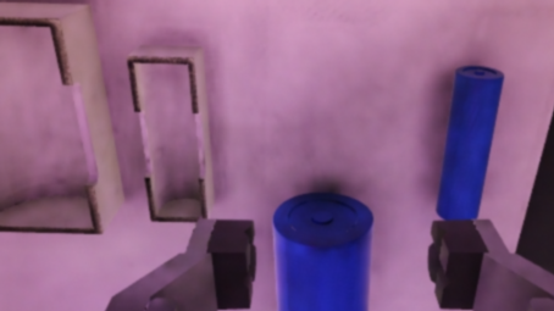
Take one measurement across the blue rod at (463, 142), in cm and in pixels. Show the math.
Actual span ≈ 1.4 cm
Opposite edges: (445, 140), (491, 146)
Span in pixels = √((491 - 445)² + (146 - 140)²) = 46 px
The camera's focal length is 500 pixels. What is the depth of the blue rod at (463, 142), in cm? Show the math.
Distance = focal length · actual span / span in pixels = 500 · 1.4 / 46 = 15.2 cm
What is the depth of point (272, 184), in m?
0.173
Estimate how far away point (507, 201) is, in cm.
17.6
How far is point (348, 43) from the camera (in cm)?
15.0
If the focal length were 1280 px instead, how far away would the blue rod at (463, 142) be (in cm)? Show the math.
Distance = focal length · actual span / span in pixels = 1280 · 1.4 / 46 = 39.0 cm
